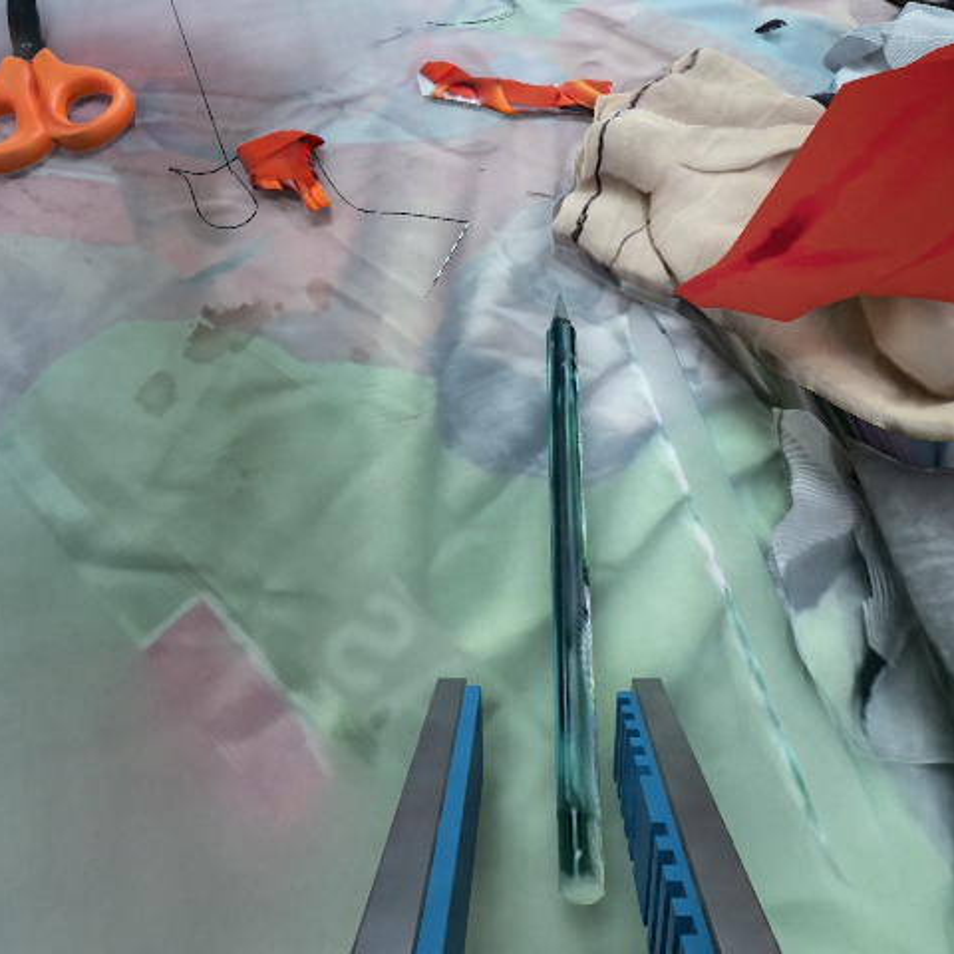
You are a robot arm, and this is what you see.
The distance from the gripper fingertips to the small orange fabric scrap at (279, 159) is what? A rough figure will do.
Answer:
The Euclidean distance from the gripper fingertips to the small orange fabric scrap at (279, 159) is 0.20 meters.
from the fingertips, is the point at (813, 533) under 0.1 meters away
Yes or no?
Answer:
Yes
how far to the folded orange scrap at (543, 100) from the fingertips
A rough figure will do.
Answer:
From the end effector fingertips to the folded orange scrap at (543, 100) it is 0.22 meters.
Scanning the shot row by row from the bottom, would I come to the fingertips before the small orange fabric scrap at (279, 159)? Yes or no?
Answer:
Yes.
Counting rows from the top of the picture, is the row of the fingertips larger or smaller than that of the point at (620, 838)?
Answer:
The row number is smaller for the fingertips.
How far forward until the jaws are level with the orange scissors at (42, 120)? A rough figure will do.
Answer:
In the gripper's forward direction, the gap from the tips to the orange scissors at (42, 120) measures 0.13 meters.
